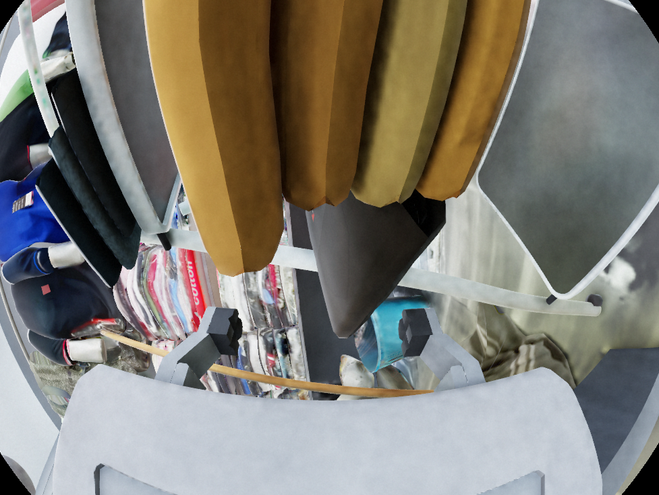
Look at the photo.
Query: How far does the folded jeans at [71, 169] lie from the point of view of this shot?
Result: I'd say 6.0 inches.
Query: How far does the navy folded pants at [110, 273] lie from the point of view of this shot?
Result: I'd say 9.3 inches.
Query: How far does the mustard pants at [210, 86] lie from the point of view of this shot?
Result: I'd say 1.4 inches.
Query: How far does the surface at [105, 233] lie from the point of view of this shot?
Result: I'd say 8.5 inches.
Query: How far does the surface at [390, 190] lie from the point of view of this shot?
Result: I'd say 3.1 inches.
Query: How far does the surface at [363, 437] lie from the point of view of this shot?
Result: I'd say 2.5 inches.
